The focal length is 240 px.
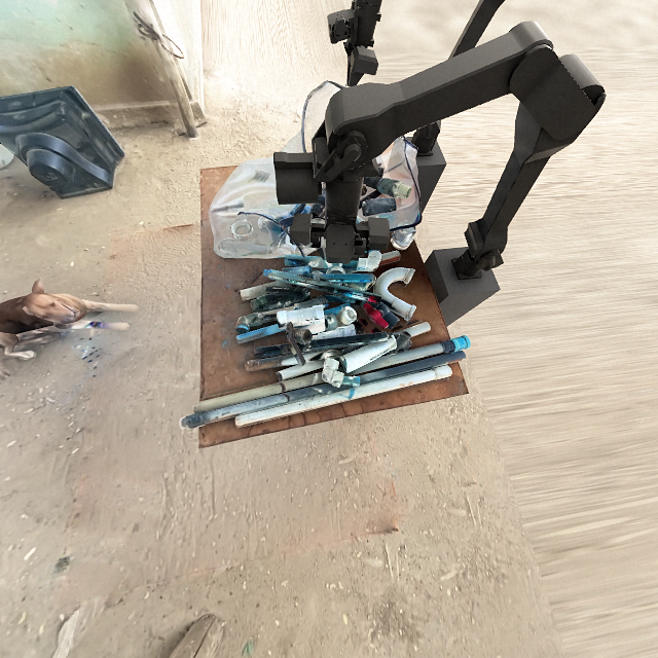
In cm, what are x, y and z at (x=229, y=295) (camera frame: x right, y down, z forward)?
(-24.2, -8.2, 57.6)

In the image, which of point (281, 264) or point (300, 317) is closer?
point (300, 317)

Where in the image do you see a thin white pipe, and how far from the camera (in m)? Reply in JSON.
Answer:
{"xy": [311, 366], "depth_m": 0.504}

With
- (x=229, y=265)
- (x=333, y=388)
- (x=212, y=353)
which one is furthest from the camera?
(x=229, y=265)

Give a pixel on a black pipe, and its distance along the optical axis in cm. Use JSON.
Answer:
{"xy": [366, 340], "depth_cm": 48.1}

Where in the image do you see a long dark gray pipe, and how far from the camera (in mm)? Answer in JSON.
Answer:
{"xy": [265, 402], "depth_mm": 478}

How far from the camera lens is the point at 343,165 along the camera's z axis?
290 millimetres

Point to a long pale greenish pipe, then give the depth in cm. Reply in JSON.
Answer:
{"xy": [206, 407], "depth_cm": 47.4}

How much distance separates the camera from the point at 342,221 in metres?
0.40

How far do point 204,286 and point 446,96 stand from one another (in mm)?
565

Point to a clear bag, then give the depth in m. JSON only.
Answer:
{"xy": [252, 223], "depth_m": 0.455}

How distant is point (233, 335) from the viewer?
542 mm

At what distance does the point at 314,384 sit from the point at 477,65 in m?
0.50

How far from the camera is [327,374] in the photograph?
0.47 metres

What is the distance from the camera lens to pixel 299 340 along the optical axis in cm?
47.9

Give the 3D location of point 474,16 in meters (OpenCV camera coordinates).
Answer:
(0.311, -0.668, 0.505)

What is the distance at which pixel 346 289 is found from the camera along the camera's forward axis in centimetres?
52.9

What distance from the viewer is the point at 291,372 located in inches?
19.62

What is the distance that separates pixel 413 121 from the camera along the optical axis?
27.4cm

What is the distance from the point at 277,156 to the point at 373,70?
49.6 cm

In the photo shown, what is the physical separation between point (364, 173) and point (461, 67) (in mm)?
134

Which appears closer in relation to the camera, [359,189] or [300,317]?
[359,189]
